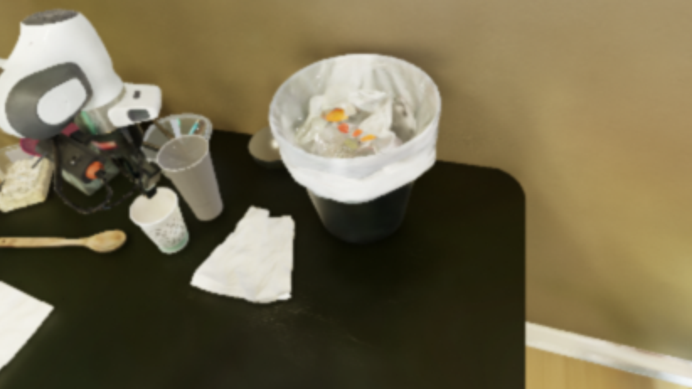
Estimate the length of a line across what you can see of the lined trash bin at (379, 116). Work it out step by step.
Real size ≈ 26.8 cm
Endpoints: (281, 154), (439, 94)
Size in pixels = √((439 − 281)² + (154 − 94)²) = 169 px
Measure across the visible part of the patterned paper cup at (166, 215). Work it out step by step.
Real size ≈ 7.6 cm
Endpoints: (148, 234), (178, 204)
Size in pixels = √((178 − 148)² + (234 − 204)²) = 42 px
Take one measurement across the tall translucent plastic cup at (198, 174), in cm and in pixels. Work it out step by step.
Real size ≈ 17.2 cm
Endpoints: (173, 140), (222, 207)
Size in pixels = √((222 − 173)² + (207 − 140)²) = 83 px
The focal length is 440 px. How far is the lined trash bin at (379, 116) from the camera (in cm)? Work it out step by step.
Depth = focal length × real size ÷ size in pixels = 440 × 26.8 ÷ 169 = 69.8 cm
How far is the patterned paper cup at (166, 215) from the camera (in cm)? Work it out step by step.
Depth = focal length × real size ÷ size in pixels = 440 × 7.6 ÷ 42 = 79.6 cm
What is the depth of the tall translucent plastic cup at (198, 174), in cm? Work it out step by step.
Depth = focal length × real size ÷ size in pixels = 440 × 17.2 ÷ 83 = 91.2 cm
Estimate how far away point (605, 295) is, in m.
1.097
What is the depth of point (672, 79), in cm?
69.6
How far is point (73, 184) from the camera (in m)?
1.060
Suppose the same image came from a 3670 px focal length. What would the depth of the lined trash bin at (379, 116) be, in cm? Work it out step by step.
Depth = focal length × real size ÷ size in pixels = 3670 × 26.8 ÷ 169 = 582.0 cm
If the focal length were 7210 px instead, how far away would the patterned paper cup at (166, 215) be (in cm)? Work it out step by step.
Depth = focal length × real size ÷ size in pixels = 7210 × 7.6 ÷ 42 = 1304.7 cm
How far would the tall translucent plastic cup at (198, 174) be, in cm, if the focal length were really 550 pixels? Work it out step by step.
Depth = focal length × real size ÷ size in pixels = 550 × 17.2 ÷ 83 = 114.0 cm
